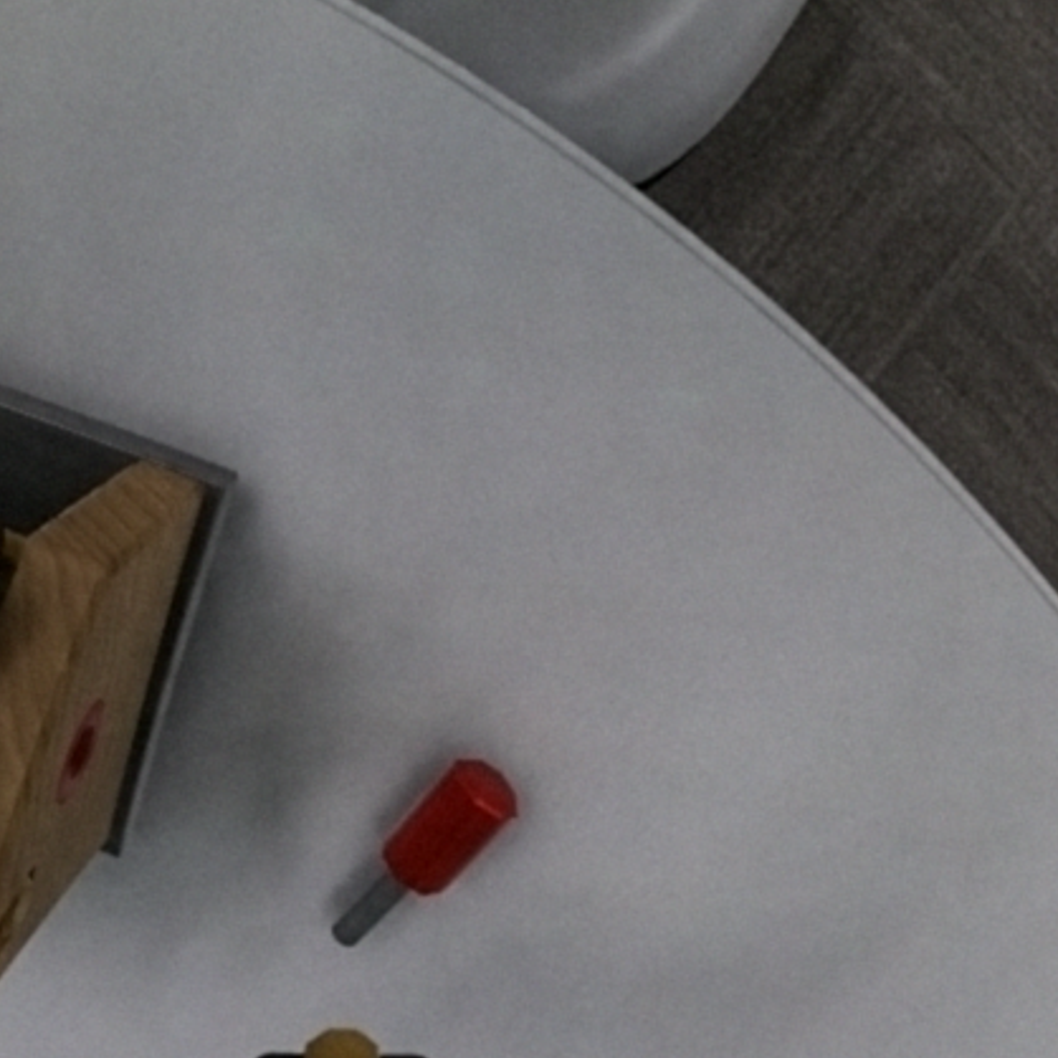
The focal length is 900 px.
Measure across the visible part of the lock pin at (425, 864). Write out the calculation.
Physical size ~ 1.7 cm
Endpoints: (391, 830), (447, 886)
Size in pixels = sqrt((447 - 391)**2 + (886 - 830)**2) = 79 px
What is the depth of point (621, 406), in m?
0.153
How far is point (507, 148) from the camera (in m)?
0.136
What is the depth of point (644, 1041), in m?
0.218
